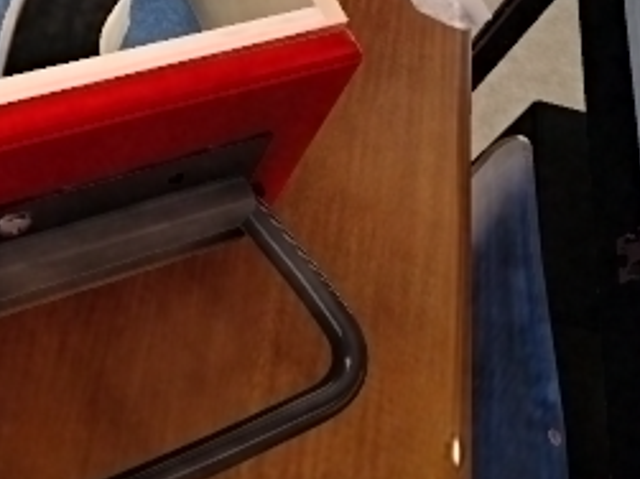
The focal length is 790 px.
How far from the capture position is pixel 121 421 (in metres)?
0.204

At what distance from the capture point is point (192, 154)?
170 mm

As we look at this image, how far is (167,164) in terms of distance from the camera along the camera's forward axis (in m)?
0.167

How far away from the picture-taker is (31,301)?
0.568 feet

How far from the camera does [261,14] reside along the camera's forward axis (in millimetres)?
190

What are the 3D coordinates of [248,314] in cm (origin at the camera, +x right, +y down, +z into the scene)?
(-2.2, 2.1, 22.9)

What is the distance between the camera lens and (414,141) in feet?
0.904

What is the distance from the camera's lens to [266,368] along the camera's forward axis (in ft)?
0.737

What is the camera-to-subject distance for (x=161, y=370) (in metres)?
0.214

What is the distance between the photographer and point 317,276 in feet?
0.618

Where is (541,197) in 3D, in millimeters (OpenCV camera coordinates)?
(130, -27, 539)
